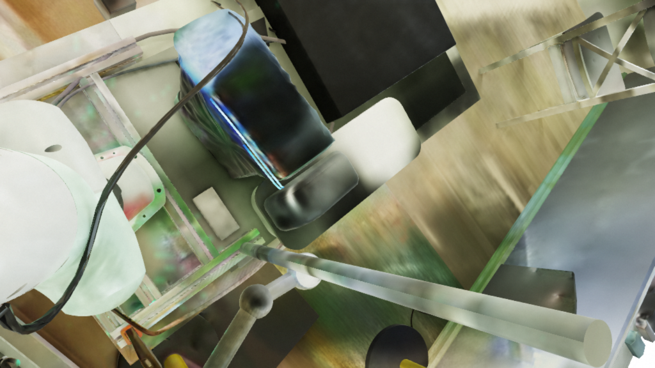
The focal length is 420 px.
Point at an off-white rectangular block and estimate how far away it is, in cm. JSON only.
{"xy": [224, 222], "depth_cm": 92.5}
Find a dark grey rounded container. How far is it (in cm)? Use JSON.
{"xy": [292, 204], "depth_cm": 78.6}
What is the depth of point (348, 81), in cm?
101.6
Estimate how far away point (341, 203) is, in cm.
93.0
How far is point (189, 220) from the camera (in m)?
0.87
